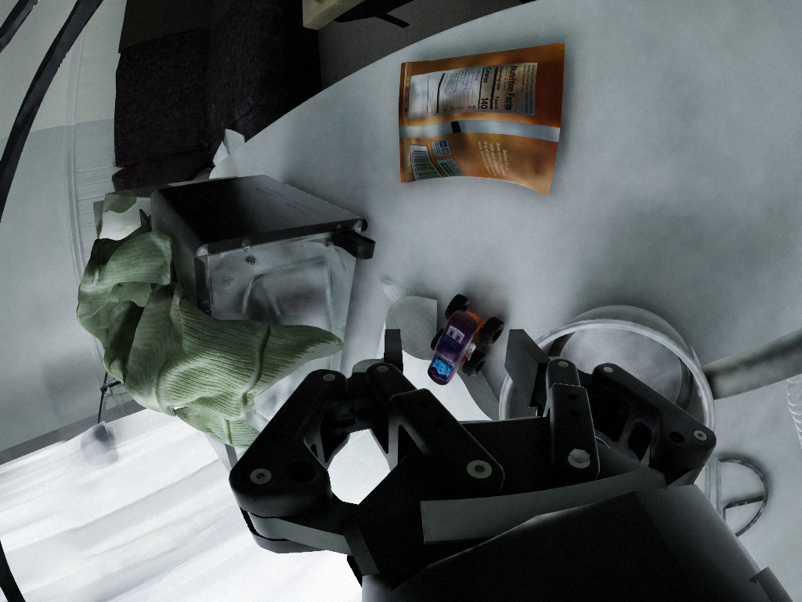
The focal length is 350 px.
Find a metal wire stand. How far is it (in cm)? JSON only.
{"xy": [718, 508], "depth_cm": 14.1}
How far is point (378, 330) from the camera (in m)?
0.426
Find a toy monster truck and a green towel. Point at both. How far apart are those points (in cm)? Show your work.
Toy monster truck: at (450, 357), depth ≈ 29.8 cm
Green towel: at (124, 303), depth ≈ 29.7 cm
Gap in the image plane ≈ 35.2 cm
Depth gap = 29.8 - 29.7 = 0.1 cm
Straight-line distance = sqrt(gap in the image plane^2 + depth gap^2) = sqrt(35.2^2 + 0.1^2) = 35.2 cm
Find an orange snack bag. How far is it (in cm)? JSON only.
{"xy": [478, 116], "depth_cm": 23.0}
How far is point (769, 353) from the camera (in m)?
0.105
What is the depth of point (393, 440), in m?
0.098
